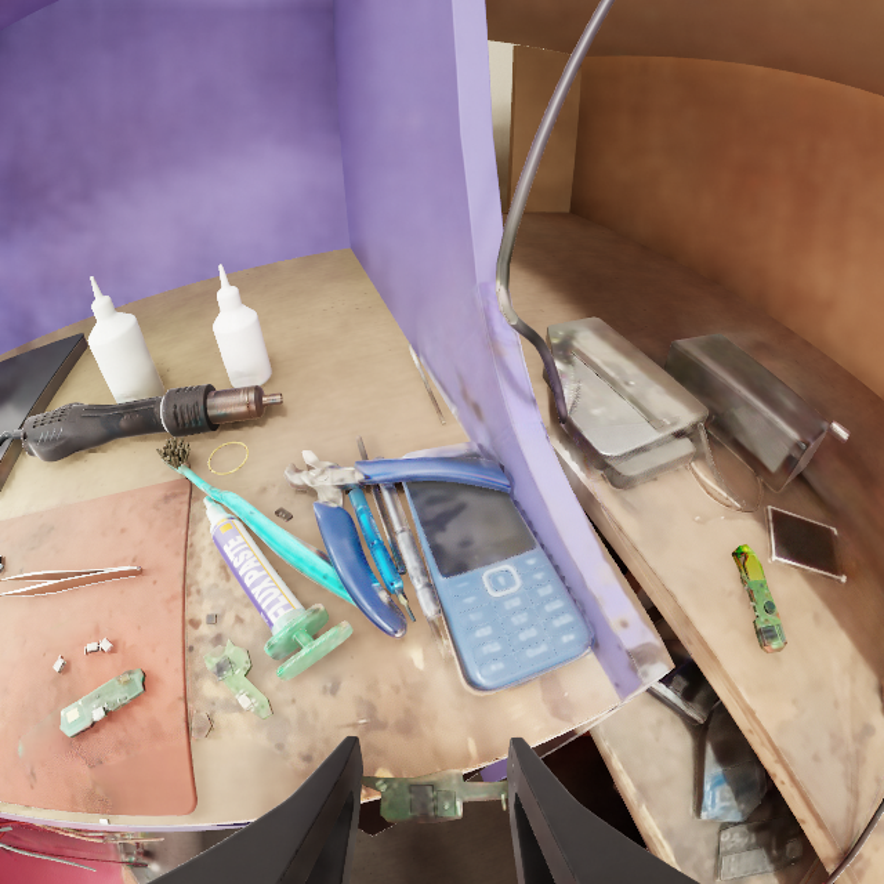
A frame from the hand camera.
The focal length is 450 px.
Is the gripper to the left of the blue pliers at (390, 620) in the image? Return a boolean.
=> False
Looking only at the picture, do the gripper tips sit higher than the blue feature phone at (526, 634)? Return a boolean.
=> False.
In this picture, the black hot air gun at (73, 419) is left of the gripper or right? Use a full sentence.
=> In this image, the black hot air gun at (73, 419) sits on the gripper's left.
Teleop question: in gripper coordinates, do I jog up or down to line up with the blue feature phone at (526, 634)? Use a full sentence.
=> For pointing at the blue feature phone at (526, 634), the required vertical shift in the gripper frame is down.
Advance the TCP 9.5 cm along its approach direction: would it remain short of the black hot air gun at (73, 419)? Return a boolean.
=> True
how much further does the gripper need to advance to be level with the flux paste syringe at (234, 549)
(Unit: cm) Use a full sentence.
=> Ignoring sideways offset, the flux paste syringe at (234, 549) is ahead of the fingertips along the tool axis by 10.0 cm.
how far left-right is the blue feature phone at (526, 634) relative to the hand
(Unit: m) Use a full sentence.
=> With respect to the gripper tips, the lateral displacement of the blue feature phone at (526, 634) is 0.037 m to the right.
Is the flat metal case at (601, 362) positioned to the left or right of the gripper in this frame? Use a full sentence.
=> From the hand's current position, the flat metal case at (601, 362) is to the right.
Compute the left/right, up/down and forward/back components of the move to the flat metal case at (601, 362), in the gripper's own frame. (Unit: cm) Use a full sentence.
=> Measured from the fingertips in the gripper's own frame, the flat metal case at (601, 362) lies 11.4 cm to the right, 9.9 cm up and 22.0 cm forward.
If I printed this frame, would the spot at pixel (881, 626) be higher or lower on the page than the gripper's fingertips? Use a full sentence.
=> In the frame, the spot at pixel (881, 626) appears higher than the gripper's fingertips.
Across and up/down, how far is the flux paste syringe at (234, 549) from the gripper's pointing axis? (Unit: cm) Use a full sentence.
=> Aligning the claw with the flux paste syringe at (234, 549) in gripper coordinates takes 9.7 cm to the left and 1.3 cm up.
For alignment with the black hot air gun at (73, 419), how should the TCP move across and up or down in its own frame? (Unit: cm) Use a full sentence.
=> The sideways and vertical offset from the gripper's axis to the black hot air gun at (73, 419) is 26.2 cm to the left and 7.0 cm up.
